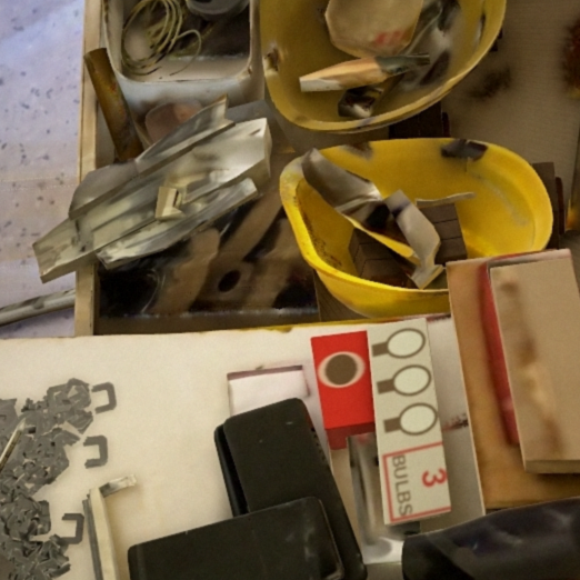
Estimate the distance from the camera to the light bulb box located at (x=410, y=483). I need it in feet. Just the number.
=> 4.9
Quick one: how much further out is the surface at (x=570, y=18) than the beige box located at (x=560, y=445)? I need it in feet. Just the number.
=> 2.0
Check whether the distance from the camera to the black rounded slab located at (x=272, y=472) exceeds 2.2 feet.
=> yes
